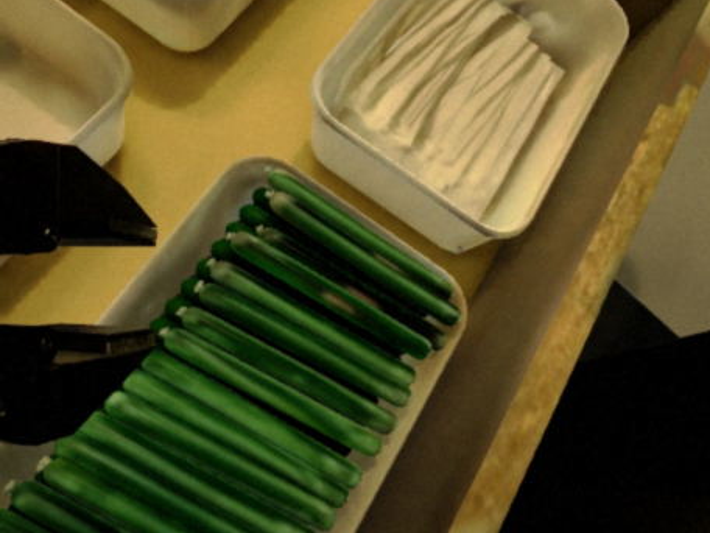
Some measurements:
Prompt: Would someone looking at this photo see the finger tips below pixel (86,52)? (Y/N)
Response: Y.

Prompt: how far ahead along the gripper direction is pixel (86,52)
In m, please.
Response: 0.157 meters.

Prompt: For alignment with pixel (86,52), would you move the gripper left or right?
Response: Left.

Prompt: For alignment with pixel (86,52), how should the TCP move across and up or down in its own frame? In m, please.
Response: 0.112 meters to the left, 0.129 meters up.

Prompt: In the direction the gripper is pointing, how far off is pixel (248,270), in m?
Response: 0.155 meters.

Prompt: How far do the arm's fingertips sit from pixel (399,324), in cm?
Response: 17.7 centimeters.

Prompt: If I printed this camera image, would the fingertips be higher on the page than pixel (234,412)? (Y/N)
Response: Y.

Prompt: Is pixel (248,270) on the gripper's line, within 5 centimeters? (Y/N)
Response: Y.

